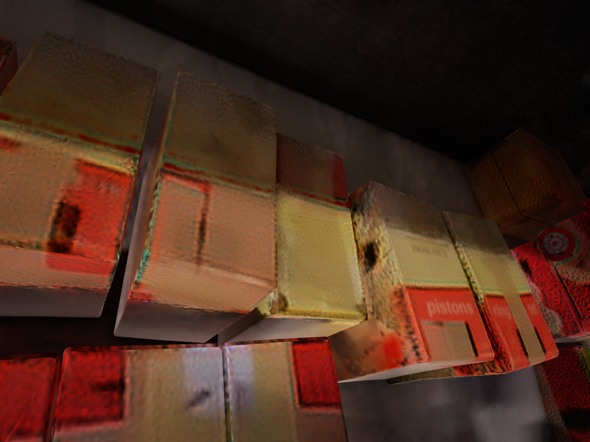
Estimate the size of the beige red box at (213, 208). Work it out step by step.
True span ≈ 14.9 cm
Endpoints: (189, 341), (235, 92)
Span in pixels = √((235 − 189)² + (341 − 92)²) = 253 px
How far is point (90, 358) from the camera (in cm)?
12.2
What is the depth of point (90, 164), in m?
0.158
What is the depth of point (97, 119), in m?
0.170
